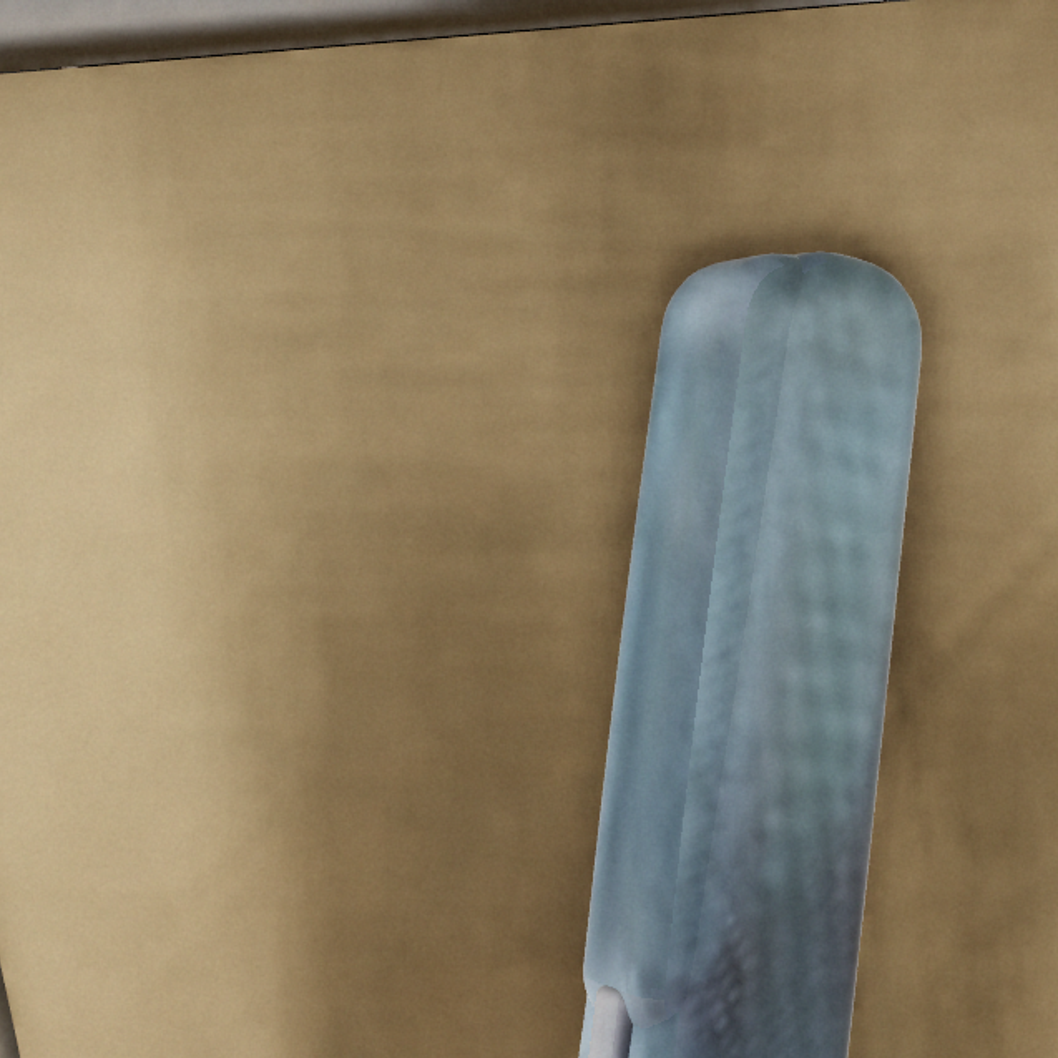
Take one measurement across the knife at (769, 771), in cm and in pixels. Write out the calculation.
Actual span ≈ 2.2 cm
Edge pixels: (606, 754), (876, 783)
Span in pixels = sqrt((876 - 606)^2 + (783 - 754)^2) = 272 px
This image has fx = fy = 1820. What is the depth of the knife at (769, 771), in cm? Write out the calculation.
Distance from the camera = focal length * actual span / span in pixels = 1820 * 2.2 / 272 = 14.7 cm
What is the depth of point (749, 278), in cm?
13.8
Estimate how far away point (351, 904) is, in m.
0.18
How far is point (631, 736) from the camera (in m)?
0.14
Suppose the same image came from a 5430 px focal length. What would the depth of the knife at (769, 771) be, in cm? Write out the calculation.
Distance from the camera = focal length * actual span / span in pixels = 5430 * 2.2 / 272 = 43.9 cm
